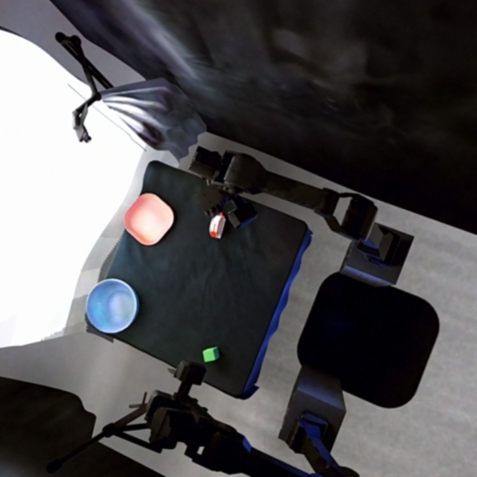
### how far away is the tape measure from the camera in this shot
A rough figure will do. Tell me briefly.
The depth at the tape measure is 1.3 metres.

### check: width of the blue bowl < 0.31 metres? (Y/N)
Y

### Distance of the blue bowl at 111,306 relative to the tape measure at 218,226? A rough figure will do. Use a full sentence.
The direct distance between the tape measure at 218,226 and the blue bowl at 111,306 works out to 0.4 metres.

